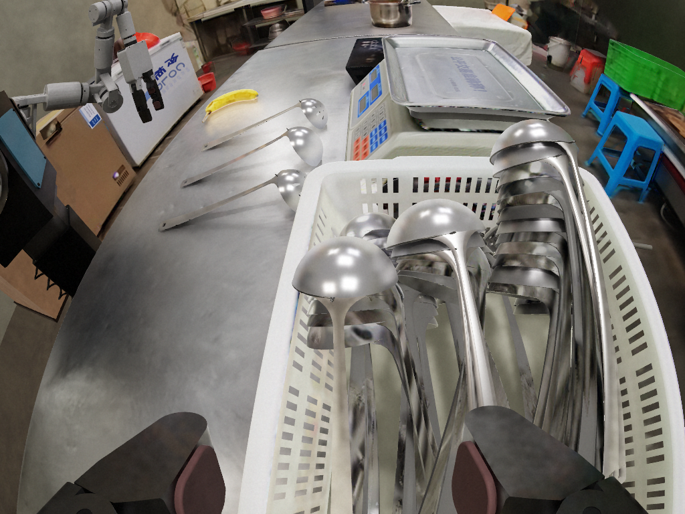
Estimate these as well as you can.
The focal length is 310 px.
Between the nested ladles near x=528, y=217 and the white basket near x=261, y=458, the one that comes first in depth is the white basket.
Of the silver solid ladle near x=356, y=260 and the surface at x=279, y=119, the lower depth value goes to the silver solid ladle near x=356, y=260.
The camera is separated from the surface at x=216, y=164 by 55.4 centimetres.
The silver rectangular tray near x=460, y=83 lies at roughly 38.4 centimetres from the camera.
